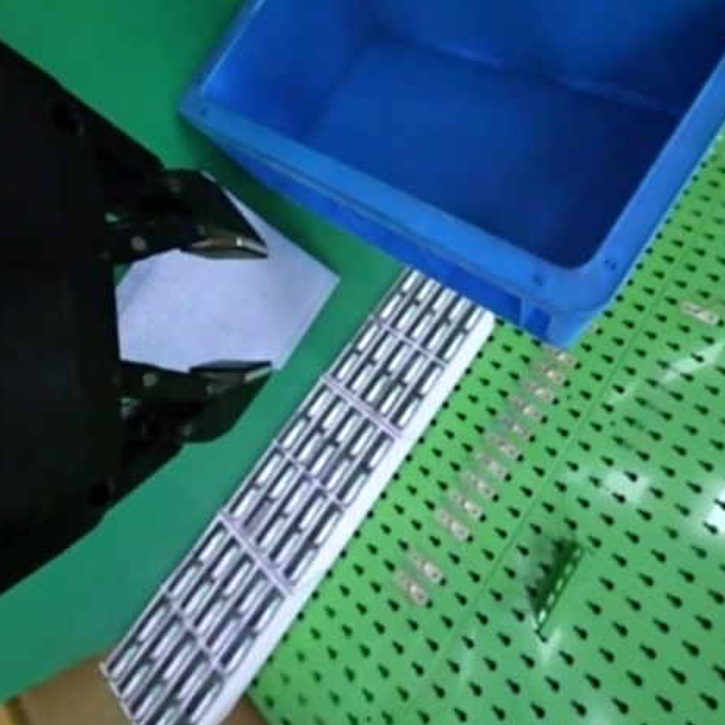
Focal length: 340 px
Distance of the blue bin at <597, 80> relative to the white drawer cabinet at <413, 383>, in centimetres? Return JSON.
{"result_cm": 53.4}
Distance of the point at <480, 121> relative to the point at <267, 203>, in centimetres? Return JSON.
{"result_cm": 26.7}
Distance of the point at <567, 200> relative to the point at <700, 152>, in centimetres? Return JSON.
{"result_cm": 11.9}
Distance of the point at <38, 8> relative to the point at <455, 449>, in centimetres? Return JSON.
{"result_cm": 80.2}
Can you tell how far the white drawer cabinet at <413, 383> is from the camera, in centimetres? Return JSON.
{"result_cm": 68.1}
